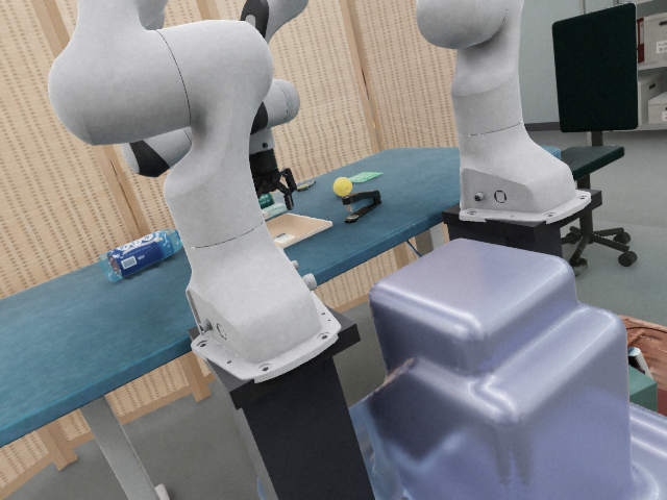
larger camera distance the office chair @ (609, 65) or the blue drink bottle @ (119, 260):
office chair
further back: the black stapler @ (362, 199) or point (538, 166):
black stapler @ (362, 199)
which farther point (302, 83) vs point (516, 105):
point (302, 83)
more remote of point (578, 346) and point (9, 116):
point (9, 116)
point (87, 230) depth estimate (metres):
1.513
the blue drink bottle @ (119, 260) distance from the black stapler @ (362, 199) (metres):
0.563
